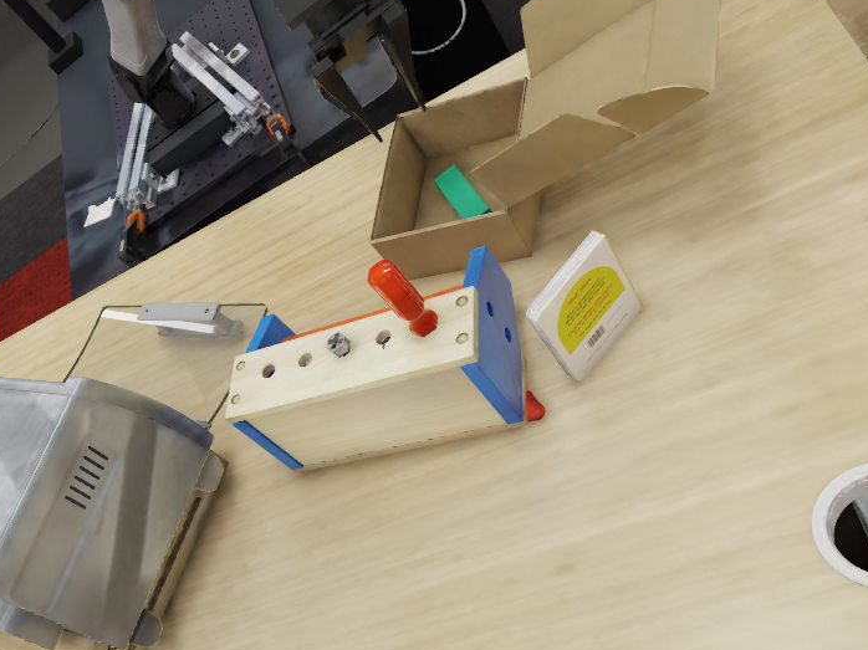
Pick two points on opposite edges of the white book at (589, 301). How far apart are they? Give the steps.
Actual size: about 9.1 cm
Edges: (549, 351), (620, 264)
Size in the image = sqrt((620 - 549)^2 + (351 - 264)^2) = 112 px
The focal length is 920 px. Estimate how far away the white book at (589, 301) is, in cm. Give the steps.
Depth = focal length * actual size / size in the image = 920 * 9.1 / 112 = 74.8 cm
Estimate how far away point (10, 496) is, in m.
0.76
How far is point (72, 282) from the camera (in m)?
1.45
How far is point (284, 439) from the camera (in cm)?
87.8
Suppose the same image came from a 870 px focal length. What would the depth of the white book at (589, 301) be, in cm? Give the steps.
Depth = focal length * actual size / size in the image = 870 * 9.1 / 112 = 70.7 cm
